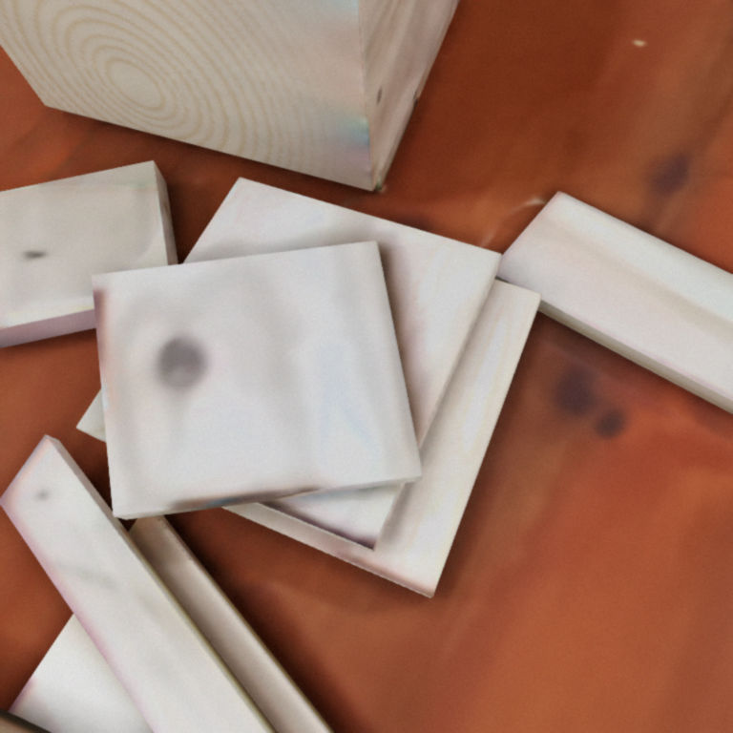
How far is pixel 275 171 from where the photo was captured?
0.866ft

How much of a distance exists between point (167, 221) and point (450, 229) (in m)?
0.123

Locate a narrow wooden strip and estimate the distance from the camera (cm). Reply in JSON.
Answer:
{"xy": [100, 567], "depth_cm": 18.5}

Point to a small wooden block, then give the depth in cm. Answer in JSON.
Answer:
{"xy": [255, 369], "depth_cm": 18.6}

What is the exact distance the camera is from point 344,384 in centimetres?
18.2

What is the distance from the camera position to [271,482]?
172 mm

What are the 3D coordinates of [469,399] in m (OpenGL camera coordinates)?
(0.036, -0.012, -0.202)

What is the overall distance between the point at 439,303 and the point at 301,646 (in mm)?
125

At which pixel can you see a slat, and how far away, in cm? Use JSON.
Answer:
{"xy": [200, 588], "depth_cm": 19.0}

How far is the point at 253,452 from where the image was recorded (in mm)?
176

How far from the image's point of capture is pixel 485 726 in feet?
0.587

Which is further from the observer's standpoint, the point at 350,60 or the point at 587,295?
the point at 587,295

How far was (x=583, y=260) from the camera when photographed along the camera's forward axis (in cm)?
22.6

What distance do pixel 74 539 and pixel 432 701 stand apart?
0.421 feet

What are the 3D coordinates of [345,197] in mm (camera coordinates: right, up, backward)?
(-10, 76, -256)

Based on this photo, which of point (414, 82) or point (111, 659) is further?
point (414, 82)

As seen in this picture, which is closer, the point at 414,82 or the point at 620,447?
the point at 620,447

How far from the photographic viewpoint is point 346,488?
0.174m

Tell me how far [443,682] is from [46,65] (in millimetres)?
287

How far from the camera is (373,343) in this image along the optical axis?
18.7cm
